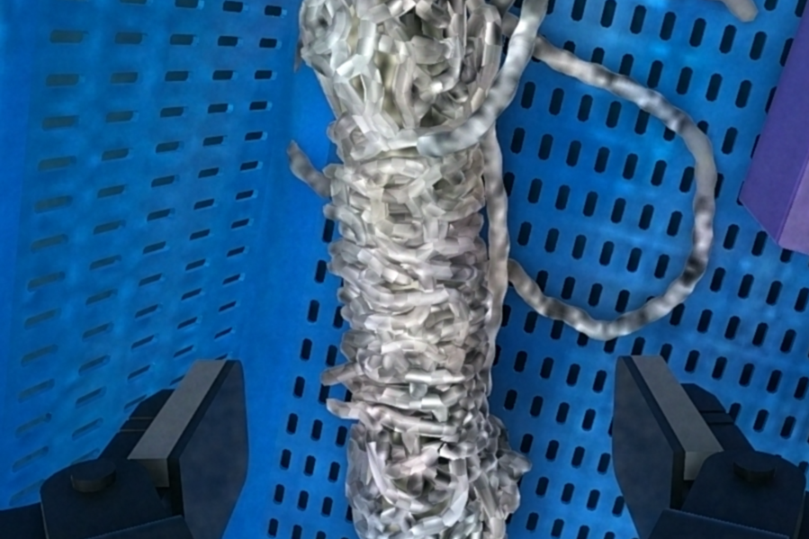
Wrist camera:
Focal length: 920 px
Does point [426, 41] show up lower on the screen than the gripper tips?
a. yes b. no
b. no
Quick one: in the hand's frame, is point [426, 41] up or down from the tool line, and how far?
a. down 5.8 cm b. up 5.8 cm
b. up 5.8 cm
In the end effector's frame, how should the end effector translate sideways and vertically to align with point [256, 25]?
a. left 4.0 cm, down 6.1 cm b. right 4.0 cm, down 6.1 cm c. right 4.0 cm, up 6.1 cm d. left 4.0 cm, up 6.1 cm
d. left 4.0 cm, up 6.1 cm
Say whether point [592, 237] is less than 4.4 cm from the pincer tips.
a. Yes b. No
b. No
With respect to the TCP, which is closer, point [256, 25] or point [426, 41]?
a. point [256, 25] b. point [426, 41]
b. point [426, 41]
